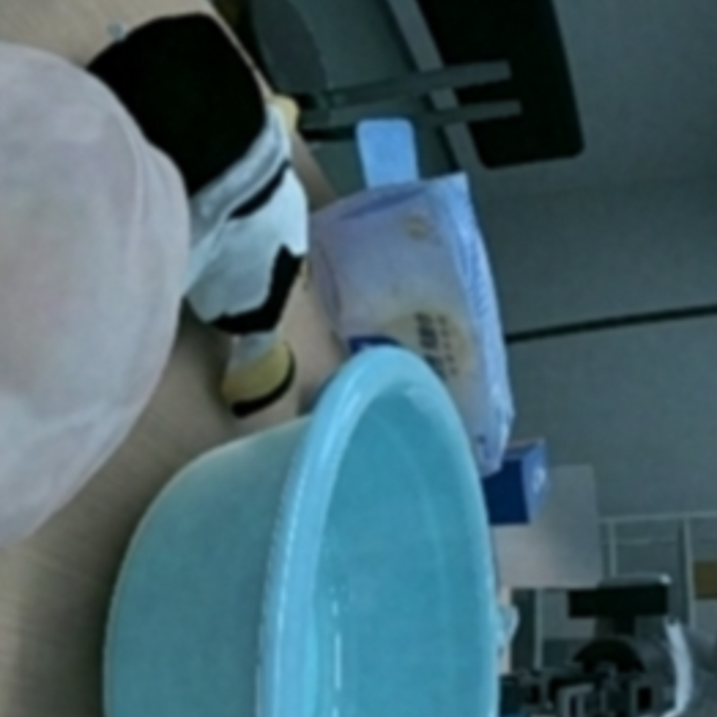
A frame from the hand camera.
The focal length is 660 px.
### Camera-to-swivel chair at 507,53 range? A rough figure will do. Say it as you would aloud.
Seventy-two centimetres

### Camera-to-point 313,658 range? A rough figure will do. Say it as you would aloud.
Thirty-one centimetres

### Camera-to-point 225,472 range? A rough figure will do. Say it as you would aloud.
Twenty centimetres

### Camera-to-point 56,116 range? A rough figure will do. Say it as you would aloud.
Nine centimetres

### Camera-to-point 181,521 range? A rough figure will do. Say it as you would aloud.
Nineteen centimetres

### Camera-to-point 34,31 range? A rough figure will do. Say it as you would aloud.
Twenty-one centimetres

